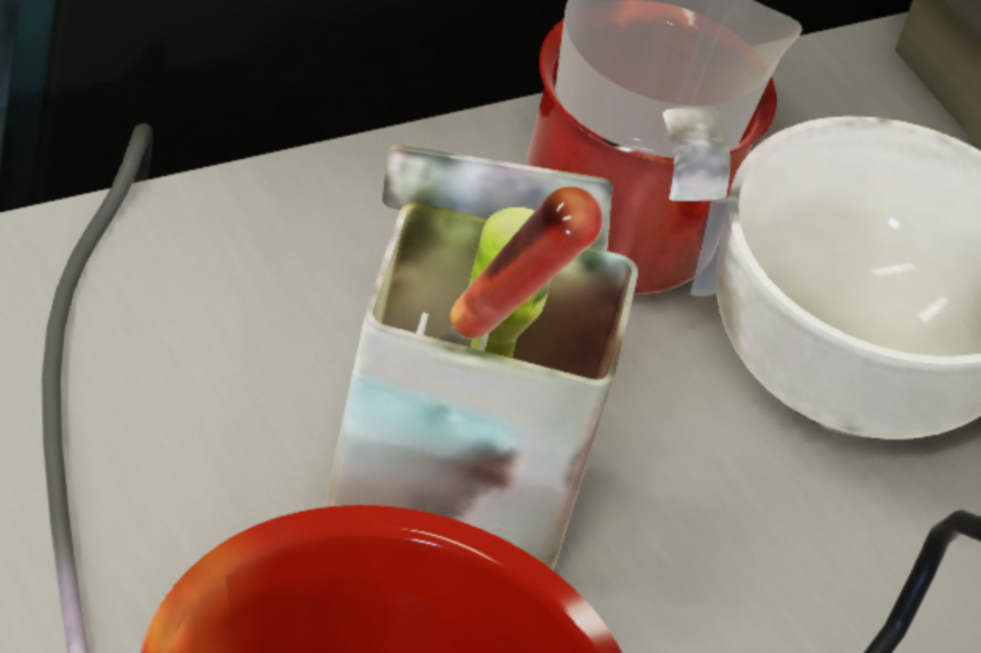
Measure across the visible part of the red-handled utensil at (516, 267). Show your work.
True size ≈ 1.7 cm
Opposite edges: (499, 250), (538, 289)
Apparent size = √((538 - 499)² + (289 - 250)²) = 55 px
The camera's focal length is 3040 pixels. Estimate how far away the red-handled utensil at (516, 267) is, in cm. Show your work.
Distance = focal length · true size / apparent size = 3040 · 1.7 / 55 = 94.0 cm
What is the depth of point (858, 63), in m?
1.269
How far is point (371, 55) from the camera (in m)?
1.271
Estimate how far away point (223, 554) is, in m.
0.959
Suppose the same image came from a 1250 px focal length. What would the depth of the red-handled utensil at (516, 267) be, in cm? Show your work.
Distance = focal length · true size / apparent size = 1250 · 1.7 / 55 = 38.6 cm
